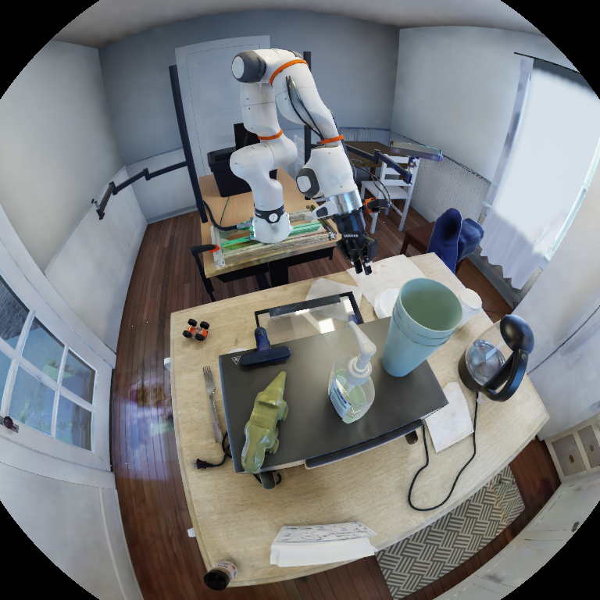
The dark clip near x=262, y=356 nearer to the lens than the cup near x=402, y=324? no
What depth does the camera see the orange toy car near x=188, y=334 at in cm? Round it. 63
depth from camera for the stacked cups near x=398, y=345
I need it in cm. Round it. 31
Camera-to-glass electric kettle near x=491, y=369 range in cm? Round it. 46
From the camera, how far is the spot at pixel x=296, y=91 in cm? Round it. 43
Which has more distance from the camera: the spot at pixel x=323, y=187 or the spot at pixel x=299, y=527? spot at pixel x=323, y=187
How much extra depth does the spot at pixel x=250, y=241 have over the spot at pixel x=299, y=427 in cm? Round it. 66
